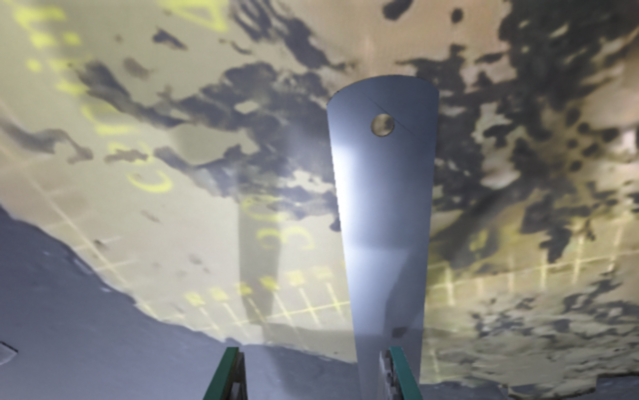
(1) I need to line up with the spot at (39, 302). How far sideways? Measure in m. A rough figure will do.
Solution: 0.10 m to the left.
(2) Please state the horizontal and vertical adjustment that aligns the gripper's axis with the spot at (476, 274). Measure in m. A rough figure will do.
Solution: 0.05 m to the right and 0.04 m up.
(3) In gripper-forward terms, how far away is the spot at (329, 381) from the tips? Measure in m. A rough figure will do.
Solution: 0.03 m.
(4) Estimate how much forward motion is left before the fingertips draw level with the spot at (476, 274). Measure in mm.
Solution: 7 mm.
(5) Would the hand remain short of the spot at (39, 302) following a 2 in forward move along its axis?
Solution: No.
